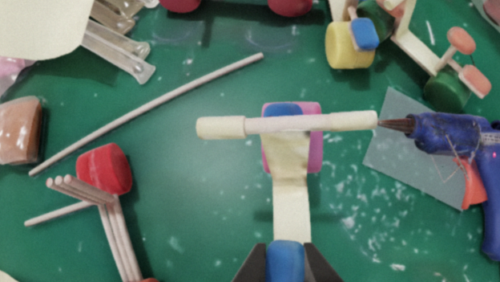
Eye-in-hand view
Input: How far left or right should I steer the arm to line up with the blue hot glue gun at pixel (477, 136), in cm? Tell me briefly.
Output: Estimate: 13.8 cm to the right.
Input: Is the orange clay at pixel (5, 136) still farther away than 6 cm along the line the tool tip is pointing?
Output: yes
Input: Which way should you move, and how far in each direction, so you point directly at the orange clay at pixel (5, 136), in cm? Tell me briefly.
Output: Shift 19.3 cm to the left and 1.9 cm up.
